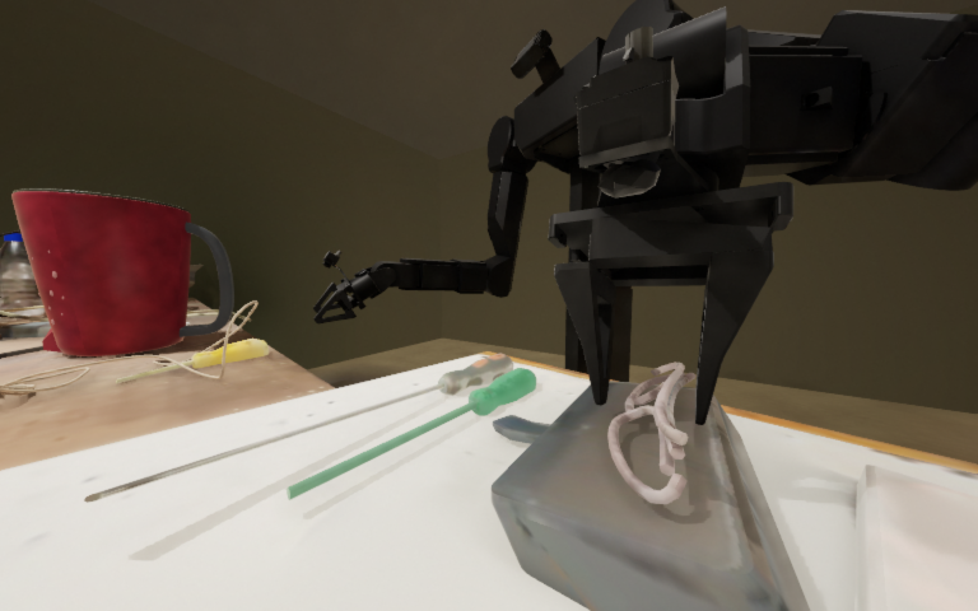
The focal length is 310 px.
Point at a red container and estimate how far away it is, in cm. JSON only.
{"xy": [125, 267], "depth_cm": 40.3}
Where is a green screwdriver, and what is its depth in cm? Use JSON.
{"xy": [488, 399], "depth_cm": 23.3}
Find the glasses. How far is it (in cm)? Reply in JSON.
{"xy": [671, 449], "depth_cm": 10.2}
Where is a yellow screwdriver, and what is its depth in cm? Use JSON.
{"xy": [238, 354], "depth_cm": 38.9}
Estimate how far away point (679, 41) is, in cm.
15.4
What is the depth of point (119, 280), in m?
0.401
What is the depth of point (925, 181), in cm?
26.0
